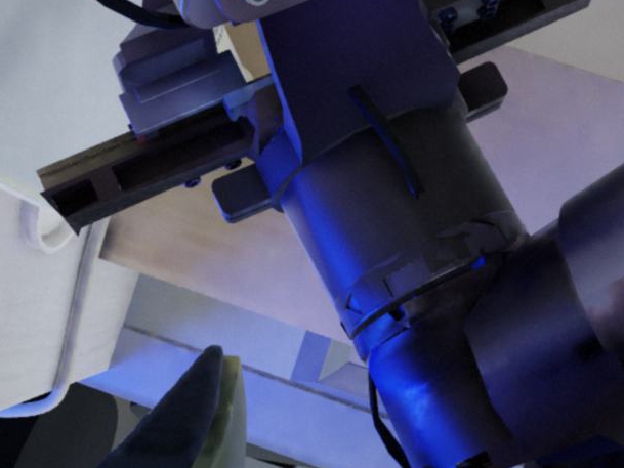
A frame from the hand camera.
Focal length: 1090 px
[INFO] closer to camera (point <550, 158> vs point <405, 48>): point <405, 48>
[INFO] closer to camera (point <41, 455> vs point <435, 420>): point <435, 420>
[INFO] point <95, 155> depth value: 30.0 centimetres
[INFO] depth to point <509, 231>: 27.6 centimetres
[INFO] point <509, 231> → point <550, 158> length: 34.5 centimetres
